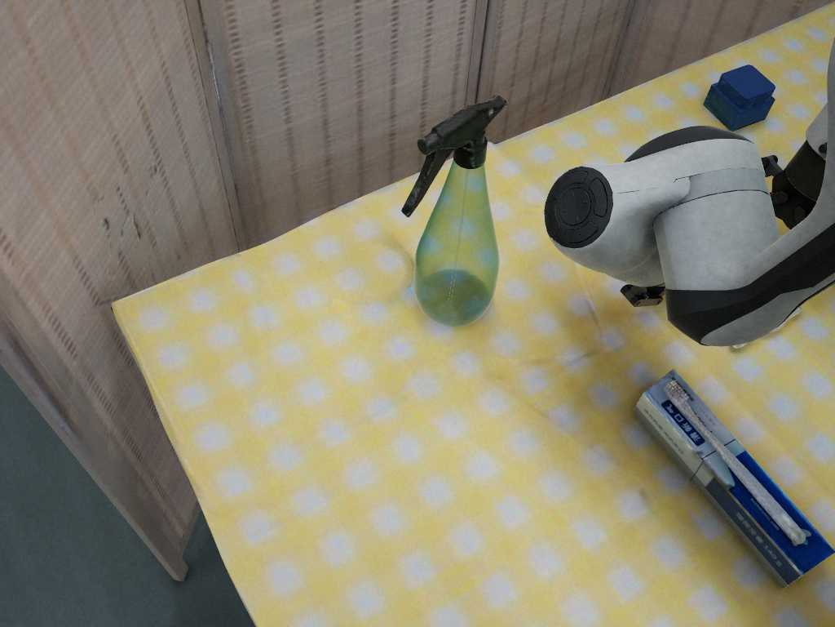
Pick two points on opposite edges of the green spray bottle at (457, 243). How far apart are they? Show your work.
Physical size ≈ 8.4 cm
Edge pixels: (420, 239), (498, 249)
Size in the image = √((498 - 420)² + (249 - 239)²) = 79 px
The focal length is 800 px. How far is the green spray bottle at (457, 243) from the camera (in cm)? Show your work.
Distance = focal length · physical size / size in the image = 800 · 8.4 / 79 = 85.1 cm
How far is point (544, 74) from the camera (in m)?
1.666
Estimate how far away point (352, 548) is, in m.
0.778
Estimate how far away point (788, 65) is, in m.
1.235
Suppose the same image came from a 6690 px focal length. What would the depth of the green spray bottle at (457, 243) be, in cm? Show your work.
Distance = focal length · physical size / size in the image = 6690 · 8.4 / 79 = 711.3 cm
